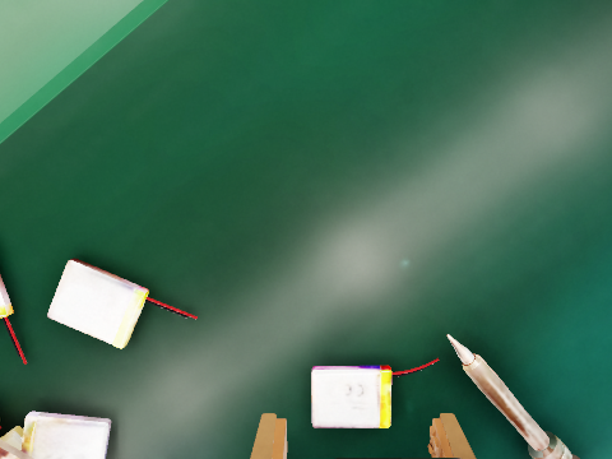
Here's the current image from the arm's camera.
Give me the range from the camera to pixel (185, 450). (in millimetres) Reply in plain English. The camera is separated from pixel (185, 450) by 172 millimeters.
Distance of pixel (571, 369) relative to the soldering iron near (517, 413) in millimetres? Reply in plain English. A straight line from the soldering iron near (517, 413) to pixel (571, 369) would be 28 millimeters long.
How far from pixel (185, 450) is the white battery near (356, 403) in millimetres? Reply in plain English. A string stretched from the white battery near (356, 403) to pixel (185, 450) would measure 64 millimeters.
